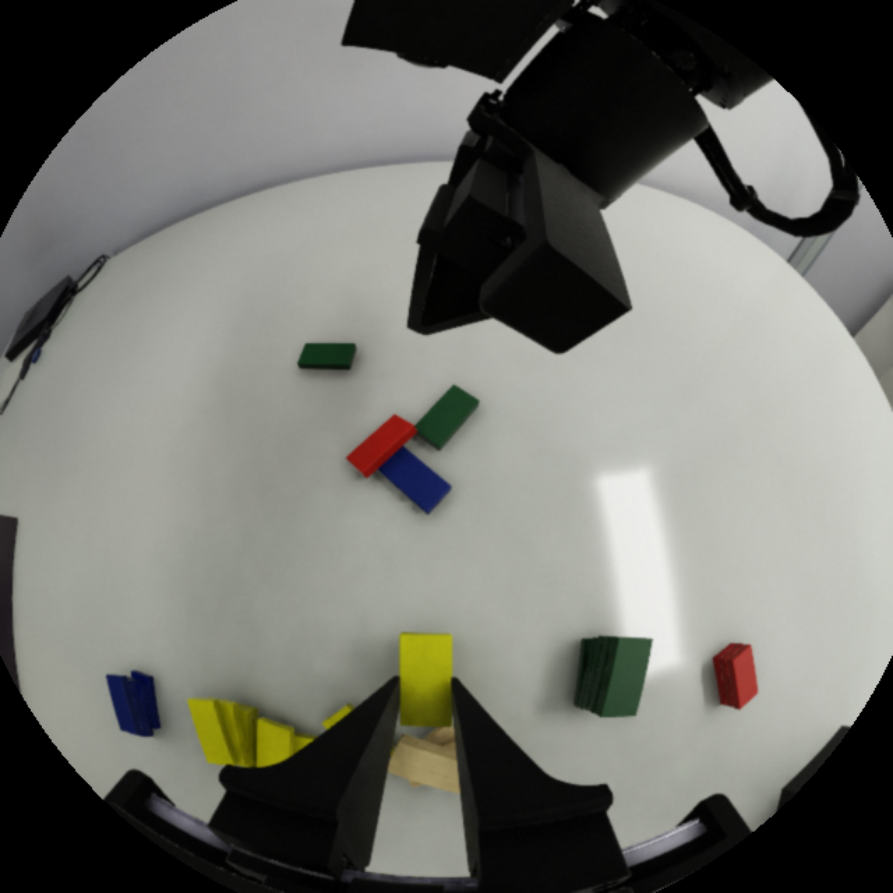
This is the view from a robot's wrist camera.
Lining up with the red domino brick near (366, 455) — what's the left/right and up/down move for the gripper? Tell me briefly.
0.039 metres left and 0.086 metres up.

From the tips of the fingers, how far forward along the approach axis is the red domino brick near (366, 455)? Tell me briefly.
0.086 metres forward.

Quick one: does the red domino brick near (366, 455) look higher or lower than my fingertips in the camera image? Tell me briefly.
In the camera image, the red domino brick near (366, 455) appears higher than the fingertips.

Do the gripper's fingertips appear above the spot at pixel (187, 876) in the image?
Yes.

